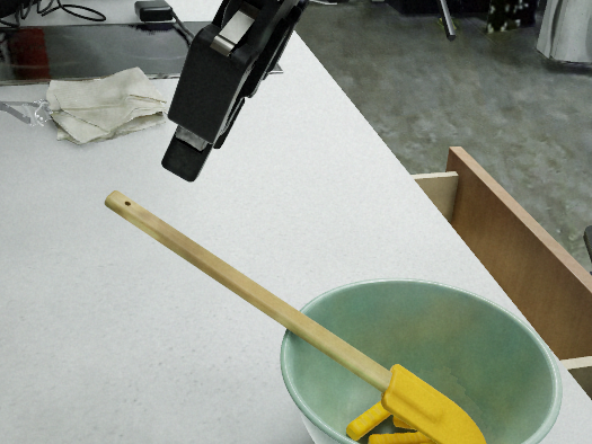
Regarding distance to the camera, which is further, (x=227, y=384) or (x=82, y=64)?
(x=82, y=64)

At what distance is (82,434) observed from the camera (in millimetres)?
488

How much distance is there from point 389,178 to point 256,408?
0.395 metres

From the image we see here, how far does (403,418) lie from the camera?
441 millimetres

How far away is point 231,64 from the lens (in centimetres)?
31.7

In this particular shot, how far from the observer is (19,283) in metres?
0.633

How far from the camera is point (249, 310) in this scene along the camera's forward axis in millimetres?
612

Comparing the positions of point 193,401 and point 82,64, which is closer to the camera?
point 193,401

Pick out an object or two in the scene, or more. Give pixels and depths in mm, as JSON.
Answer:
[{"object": "spatula", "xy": [423, 407], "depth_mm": 449}, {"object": "power brick", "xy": [0, 5], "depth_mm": 1330}, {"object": "beige folded cloth", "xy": [134, 96], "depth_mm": 983}]

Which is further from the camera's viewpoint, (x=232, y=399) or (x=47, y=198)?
(x=47, y=198)

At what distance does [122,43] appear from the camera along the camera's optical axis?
122.8cm

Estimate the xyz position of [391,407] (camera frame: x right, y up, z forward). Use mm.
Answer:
(59, -114, 441)

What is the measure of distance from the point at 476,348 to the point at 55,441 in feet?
0.958

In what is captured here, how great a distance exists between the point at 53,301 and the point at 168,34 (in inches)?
30.83

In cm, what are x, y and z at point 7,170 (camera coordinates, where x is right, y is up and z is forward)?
(-32.9, 5.8, 81.7)

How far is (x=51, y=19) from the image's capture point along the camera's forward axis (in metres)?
1.354

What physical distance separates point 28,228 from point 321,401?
1.254 ft

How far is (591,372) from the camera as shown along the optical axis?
663 mm
